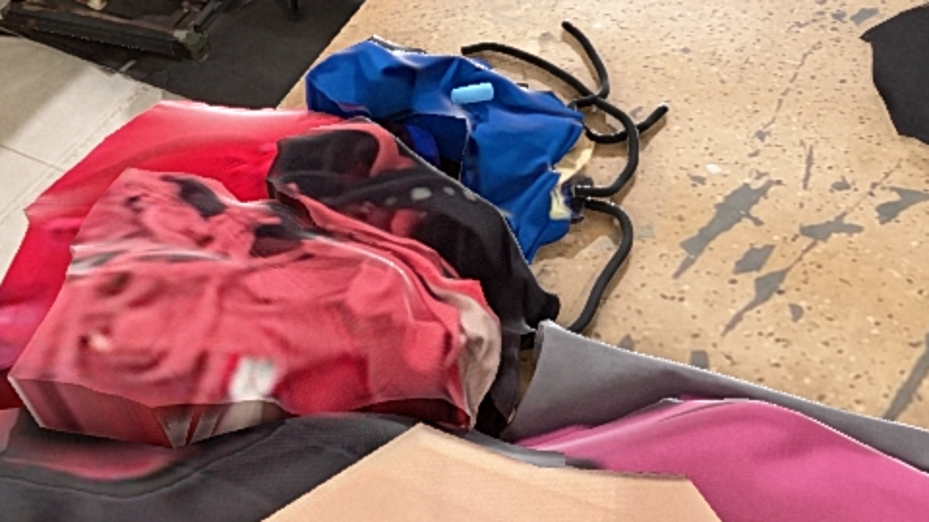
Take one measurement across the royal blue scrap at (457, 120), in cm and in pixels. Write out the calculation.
Actual size: about 15.0 cm
Edges: (352, 45), (555, 189)
Size in the image = sqrt((555 - 352)^2 + (189 - 45)^2) = 249 px
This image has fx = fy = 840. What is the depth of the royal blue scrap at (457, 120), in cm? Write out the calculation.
Distance = focal length * actual size / size in the image = 840 * 15.0 / 249 = 50.6 cm
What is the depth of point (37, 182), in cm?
176.5
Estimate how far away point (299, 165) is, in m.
0.404
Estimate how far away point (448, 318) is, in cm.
35.9
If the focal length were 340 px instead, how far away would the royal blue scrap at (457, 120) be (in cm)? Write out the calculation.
Distance = focal length * actual size / size in the image = 340 * 15.0 / 249 = 20.5 cm
